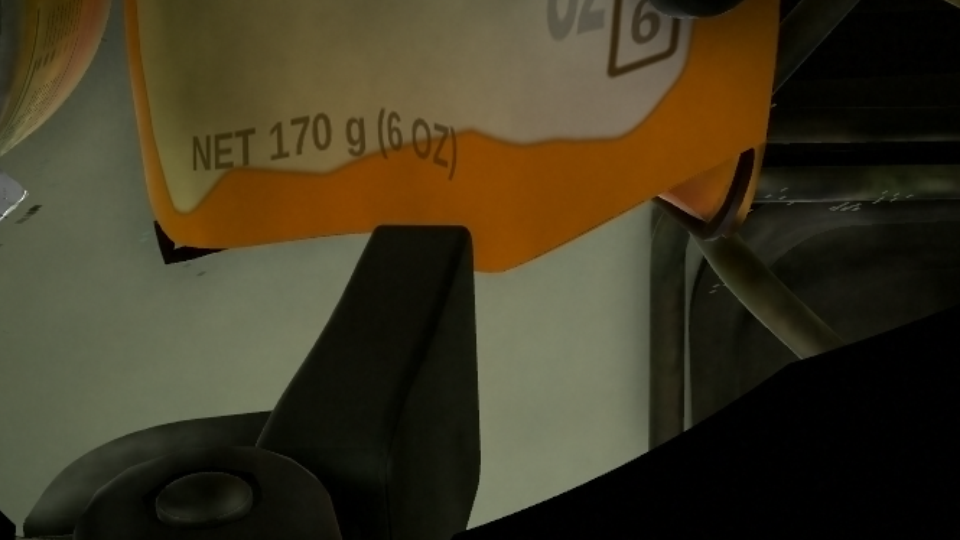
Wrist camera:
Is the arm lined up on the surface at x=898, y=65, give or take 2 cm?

no

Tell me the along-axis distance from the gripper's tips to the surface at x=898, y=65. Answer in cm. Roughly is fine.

19

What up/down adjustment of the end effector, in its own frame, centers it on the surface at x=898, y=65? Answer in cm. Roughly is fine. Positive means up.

-3

